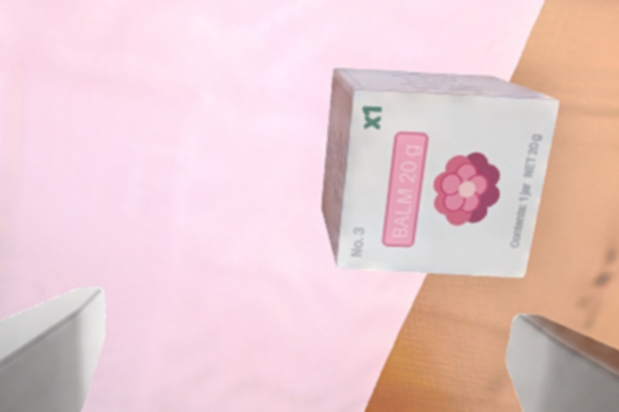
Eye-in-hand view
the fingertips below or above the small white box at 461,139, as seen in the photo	Below.
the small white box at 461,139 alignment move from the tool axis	1.4 inches to the right, 1.1 inches up.
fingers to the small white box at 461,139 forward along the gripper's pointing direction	1.3 inches.
